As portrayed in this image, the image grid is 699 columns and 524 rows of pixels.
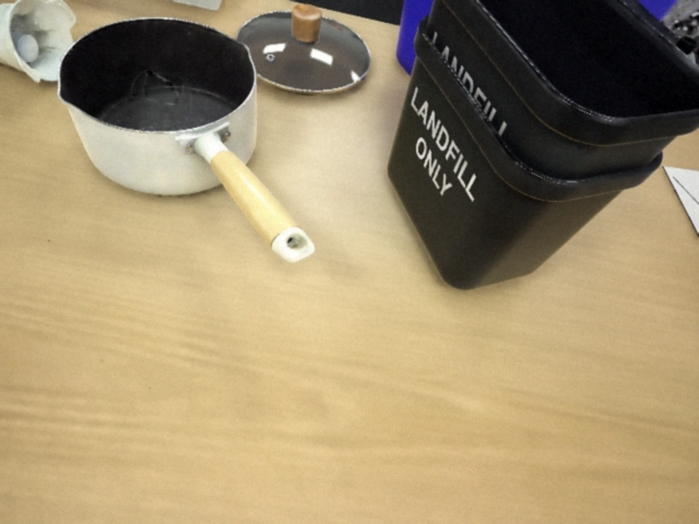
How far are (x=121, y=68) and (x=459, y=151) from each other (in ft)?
1.16

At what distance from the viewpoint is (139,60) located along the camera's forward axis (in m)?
0.46

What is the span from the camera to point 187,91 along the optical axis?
1.635 feet

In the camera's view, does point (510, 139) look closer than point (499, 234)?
Yes

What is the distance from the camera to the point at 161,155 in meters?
0.37

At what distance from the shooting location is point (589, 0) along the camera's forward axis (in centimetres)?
33.6

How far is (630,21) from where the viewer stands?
1.019ft

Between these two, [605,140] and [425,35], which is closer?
[605,140]

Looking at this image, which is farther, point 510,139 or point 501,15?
point 501,15

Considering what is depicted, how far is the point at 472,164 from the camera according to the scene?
31.9 cm

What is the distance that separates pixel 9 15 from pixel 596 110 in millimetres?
522

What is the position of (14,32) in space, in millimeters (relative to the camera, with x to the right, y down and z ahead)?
(-340, -234, 460)

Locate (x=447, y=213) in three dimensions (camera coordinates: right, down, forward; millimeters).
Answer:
(79, -39, 367)

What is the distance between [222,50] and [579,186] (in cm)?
36.3

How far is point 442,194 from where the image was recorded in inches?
14.45

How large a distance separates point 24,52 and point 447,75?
433 millimetres

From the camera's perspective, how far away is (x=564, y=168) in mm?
267
